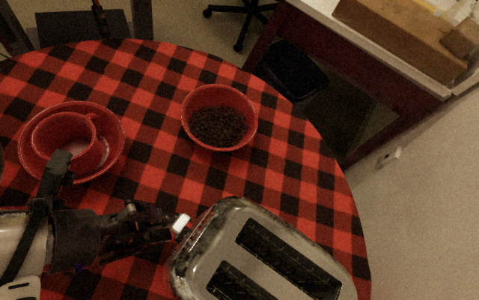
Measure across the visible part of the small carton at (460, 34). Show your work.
Real size ~ 8.5 cm
Edges: (454, 27), (473, 49)
Apparent size = sqrt((473 - 454)**2 + (49 - 27)**2) = 29 px
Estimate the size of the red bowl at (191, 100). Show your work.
Real size ~ 16.2 cm
Edges: (180, 117), (258, 117)
Apparent size = 258 - 180 = 78 px
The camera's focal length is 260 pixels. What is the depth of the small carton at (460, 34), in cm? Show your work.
Distance from the camera = focal length * real size / apparent size = 260 * 8.5 / 29 = 76.2 cm
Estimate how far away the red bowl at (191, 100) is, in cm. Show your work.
Distance from the camera = focal length * real size / apparent size = 260 * 16.2 / 78 = 54.0 cm
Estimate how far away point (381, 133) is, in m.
1.136
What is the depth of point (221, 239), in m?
0.307
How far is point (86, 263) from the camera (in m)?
0.317
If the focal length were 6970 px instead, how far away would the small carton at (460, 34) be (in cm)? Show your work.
Distance from the camera = focal length * real size / apparent size = 6970 * 8.5 / 29 = 2042.9 cm
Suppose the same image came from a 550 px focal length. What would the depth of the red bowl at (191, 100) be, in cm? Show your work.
Distance from the camera = focal length * real size / apparent size = 550 * 16.2 / 78 = 114.2 cm
